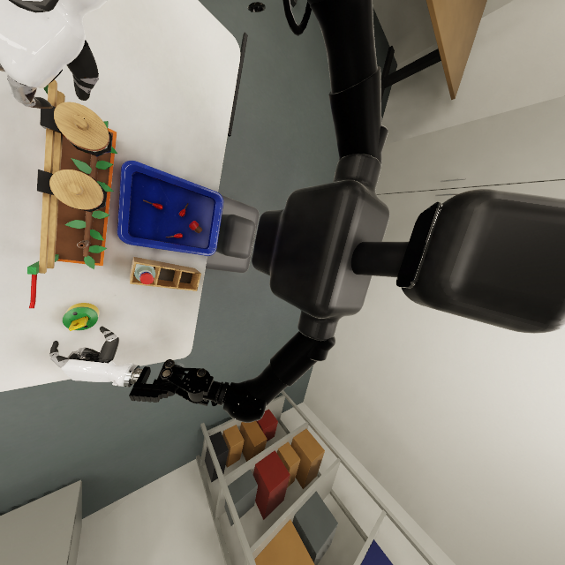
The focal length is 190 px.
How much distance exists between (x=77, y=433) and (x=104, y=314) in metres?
1.349

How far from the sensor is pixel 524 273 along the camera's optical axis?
0.184m

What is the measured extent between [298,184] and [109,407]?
229.0cm

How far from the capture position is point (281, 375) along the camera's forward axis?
1.546 feet

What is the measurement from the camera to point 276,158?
5.066ft

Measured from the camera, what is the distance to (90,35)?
16.43 inches

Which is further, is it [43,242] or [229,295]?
[229,295]

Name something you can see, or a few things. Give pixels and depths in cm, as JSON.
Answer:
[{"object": "round wooden lid", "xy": [73, 189], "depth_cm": 30.6}, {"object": "green lid", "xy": [91, 315], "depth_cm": 51.1}, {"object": "blue container", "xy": [153, 230], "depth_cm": 58.1}, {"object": "crate", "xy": [164, 274], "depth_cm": 62.8}]

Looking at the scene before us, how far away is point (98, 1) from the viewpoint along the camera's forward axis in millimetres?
181

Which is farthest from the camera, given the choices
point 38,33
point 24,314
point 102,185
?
point 24,314

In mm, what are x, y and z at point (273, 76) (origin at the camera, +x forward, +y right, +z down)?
(1354, -68, -1507)

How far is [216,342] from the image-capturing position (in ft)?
5.471

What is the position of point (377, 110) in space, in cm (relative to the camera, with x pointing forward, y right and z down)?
(34.9, 17.9, -32.3)

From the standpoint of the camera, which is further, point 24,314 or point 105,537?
point 105,537

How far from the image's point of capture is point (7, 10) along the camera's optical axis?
6.63 inches

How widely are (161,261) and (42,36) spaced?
0.501 m

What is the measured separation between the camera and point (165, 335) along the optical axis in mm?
691

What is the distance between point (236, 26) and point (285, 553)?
335.9cm
